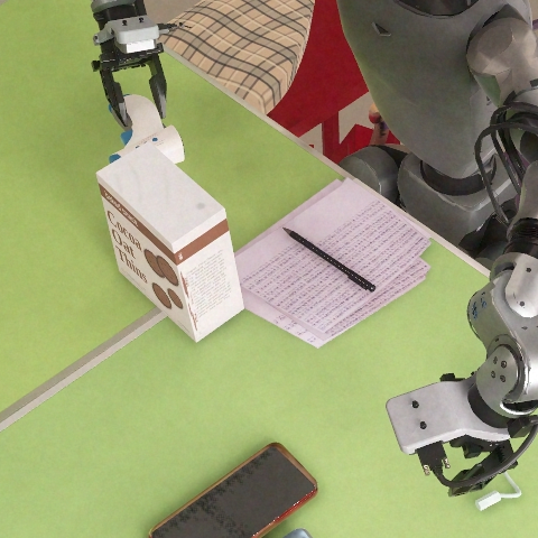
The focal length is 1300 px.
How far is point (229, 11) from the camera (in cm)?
212.2
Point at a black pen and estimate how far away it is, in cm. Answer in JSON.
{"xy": [296, 237], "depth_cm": 152.7}
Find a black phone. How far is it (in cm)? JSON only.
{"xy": [274, 467], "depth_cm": 131.4}
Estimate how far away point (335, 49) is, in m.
2.195
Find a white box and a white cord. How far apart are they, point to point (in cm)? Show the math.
White box: pixel (188, 256), depth ≈ 133.7 cm
White cord: pixel (491, 497), depth ≈ 128.2 cm
Offset in the image plane ≈ 38.8 cm
Depth offset = 133.7 - 128.2 = 5.5 cm
Straight-line distance = sqrt(offset in the image plane^2 + depth offset^2) = sqrt(38.8^2 + 5.5^2) = 39.2 cm
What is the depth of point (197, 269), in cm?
136.1
